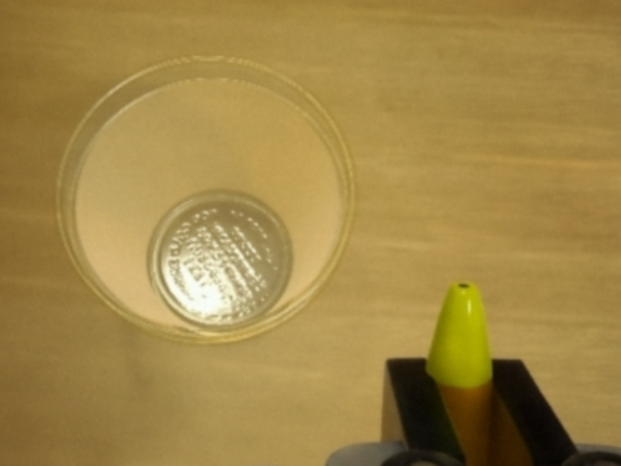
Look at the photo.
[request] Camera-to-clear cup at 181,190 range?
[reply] ~37.2 cm
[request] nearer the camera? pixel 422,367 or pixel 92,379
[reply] pixel 422,367
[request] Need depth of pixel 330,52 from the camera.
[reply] ~40.9 cm
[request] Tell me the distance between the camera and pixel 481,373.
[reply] ~15.6 cm
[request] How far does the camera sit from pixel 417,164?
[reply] ~39.4 cm
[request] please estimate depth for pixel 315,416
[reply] ~36.1 cm
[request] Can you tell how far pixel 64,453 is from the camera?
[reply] ~35.5 cm
